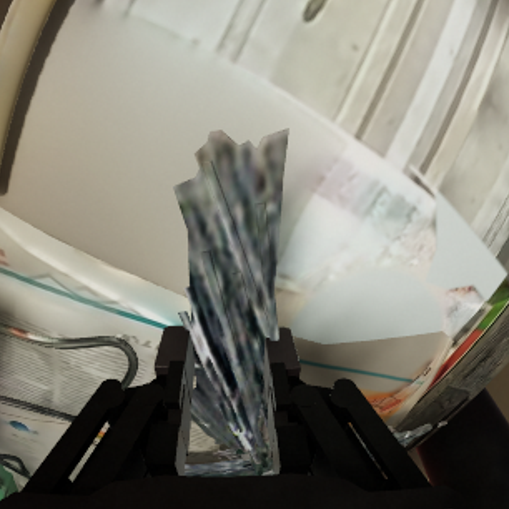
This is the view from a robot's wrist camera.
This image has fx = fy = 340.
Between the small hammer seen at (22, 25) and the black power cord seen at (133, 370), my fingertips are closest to the black power cord.
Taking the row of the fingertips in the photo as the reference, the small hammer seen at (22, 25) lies above it.
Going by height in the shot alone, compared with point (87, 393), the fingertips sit higher.
